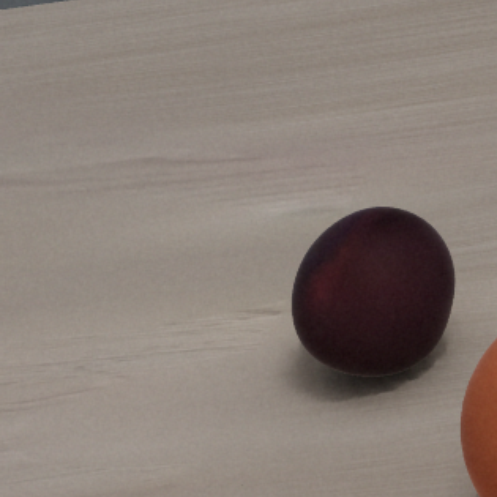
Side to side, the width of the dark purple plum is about two inches.
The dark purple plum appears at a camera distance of thirty-eight inches.
